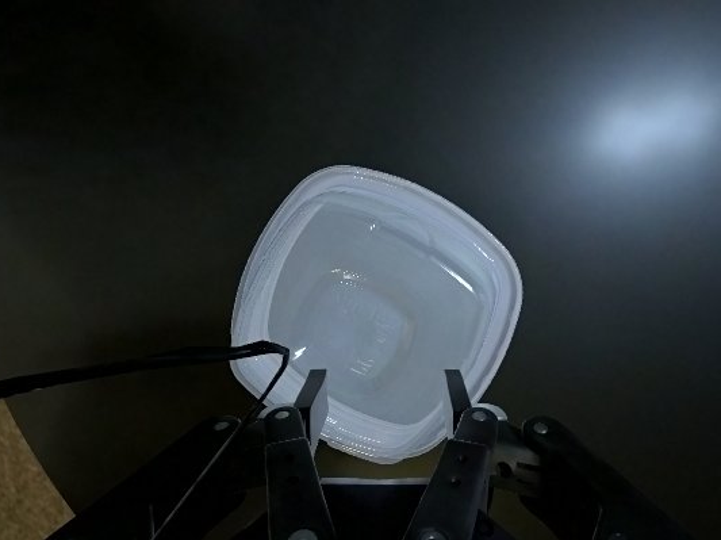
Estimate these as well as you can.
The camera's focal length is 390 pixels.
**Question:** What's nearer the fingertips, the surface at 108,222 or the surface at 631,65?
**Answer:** surface at 631,65

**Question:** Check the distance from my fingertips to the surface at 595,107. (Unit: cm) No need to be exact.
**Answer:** 21

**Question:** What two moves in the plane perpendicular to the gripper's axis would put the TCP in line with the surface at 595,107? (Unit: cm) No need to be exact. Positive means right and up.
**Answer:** 13, 14

